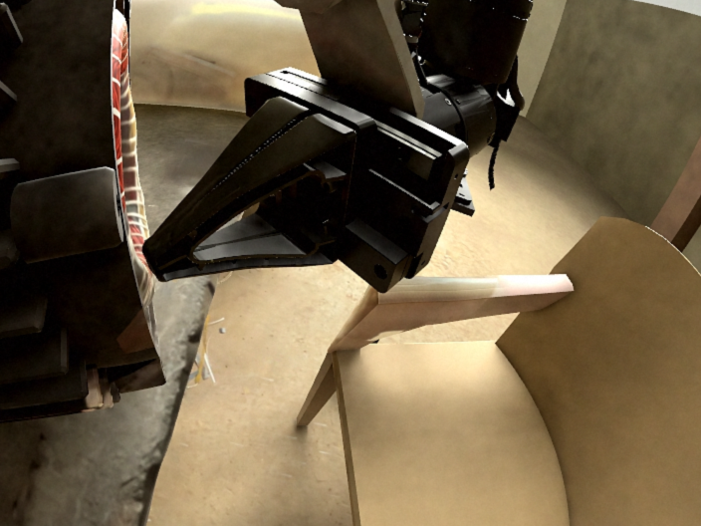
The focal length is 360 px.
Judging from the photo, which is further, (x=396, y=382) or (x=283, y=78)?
(x=396, y=382)

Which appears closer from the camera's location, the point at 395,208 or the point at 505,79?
the point at 395,208

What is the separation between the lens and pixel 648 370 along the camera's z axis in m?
0.454

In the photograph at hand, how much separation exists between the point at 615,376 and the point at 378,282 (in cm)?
63.7

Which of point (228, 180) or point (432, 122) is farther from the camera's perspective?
point (432, 122)

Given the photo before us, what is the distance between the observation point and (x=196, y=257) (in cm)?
11.1

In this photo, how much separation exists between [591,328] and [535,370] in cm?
15.3

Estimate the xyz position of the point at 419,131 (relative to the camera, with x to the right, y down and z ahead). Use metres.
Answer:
(0.026, -0.047, 0.121)

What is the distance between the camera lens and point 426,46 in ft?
0.504

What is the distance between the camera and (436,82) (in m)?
0.172

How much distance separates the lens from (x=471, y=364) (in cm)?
68.7

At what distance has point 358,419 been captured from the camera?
53.7 cm

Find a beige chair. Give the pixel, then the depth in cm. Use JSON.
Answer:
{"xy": [444, 453], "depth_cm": 52.5}

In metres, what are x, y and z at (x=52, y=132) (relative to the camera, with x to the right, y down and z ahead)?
(-0.070, -0.032, 0.059)

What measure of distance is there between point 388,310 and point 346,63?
411 mm

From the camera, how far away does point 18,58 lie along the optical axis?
4.9 centimetres

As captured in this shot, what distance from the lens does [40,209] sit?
5.5cm

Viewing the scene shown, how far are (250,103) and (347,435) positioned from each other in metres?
0.505
